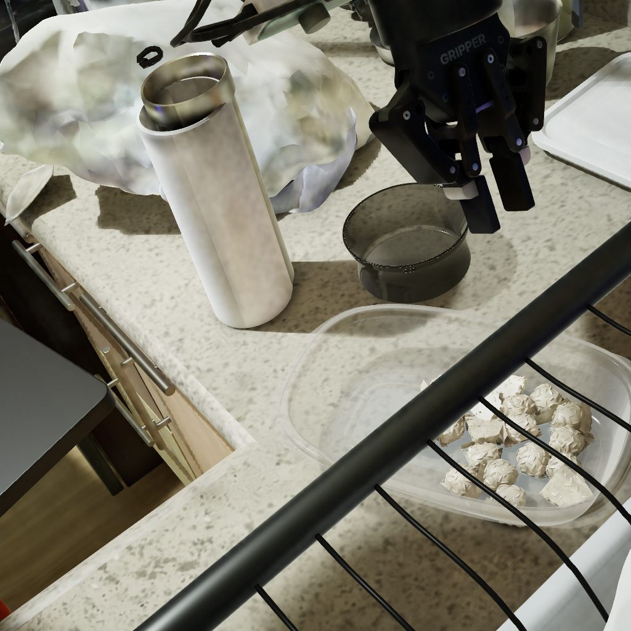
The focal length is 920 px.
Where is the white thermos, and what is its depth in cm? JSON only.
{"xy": [194, 121], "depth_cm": 66.8}
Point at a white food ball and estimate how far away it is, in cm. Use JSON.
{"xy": [565, 416], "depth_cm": 63.6}
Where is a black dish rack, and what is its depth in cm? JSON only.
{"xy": [244, 573], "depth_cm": 23.4}
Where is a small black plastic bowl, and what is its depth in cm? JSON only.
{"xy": [429, 261], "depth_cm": 72.9}
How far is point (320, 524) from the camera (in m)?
0.241
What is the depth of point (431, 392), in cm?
26.0
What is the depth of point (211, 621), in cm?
23.0
